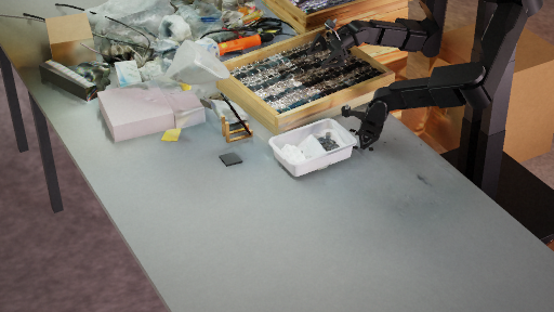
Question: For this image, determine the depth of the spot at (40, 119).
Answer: 372 centimeters

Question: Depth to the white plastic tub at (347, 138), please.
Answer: 294 centimeters

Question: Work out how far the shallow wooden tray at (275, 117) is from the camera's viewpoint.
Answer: 299 centimeters

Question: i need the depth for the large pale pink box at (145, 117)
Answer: 303 centimeters

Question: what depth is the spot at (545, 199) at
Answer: 360 centimeters

